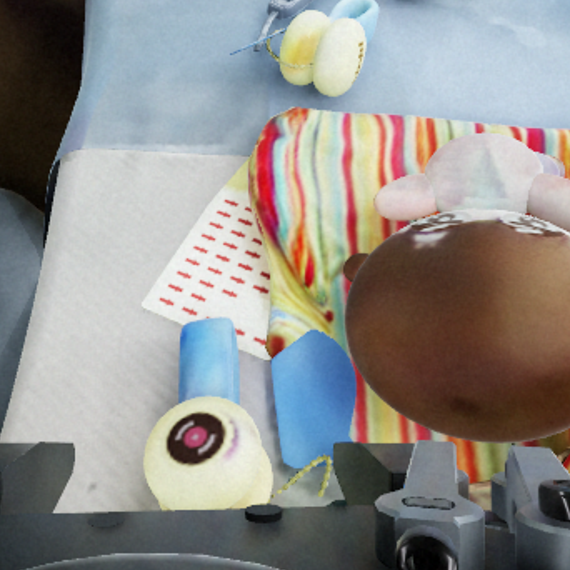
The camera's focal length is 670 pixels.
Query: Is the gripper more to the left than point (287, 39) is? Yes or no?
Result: yes
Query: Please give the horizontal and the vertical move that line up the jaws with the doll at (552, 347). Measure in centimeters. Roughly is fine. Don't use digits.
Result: eleven centimetres right, then three centimetres up
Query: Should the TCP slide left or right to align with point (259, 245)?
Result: right
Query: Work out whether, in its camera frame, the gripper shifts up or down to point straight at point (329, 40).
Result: up
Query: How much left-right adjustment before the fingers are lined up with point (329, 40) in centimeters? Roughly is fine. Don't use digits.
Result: six centimetres right
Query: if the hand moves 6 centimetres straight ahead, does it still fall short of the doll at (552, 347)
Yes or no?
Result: no
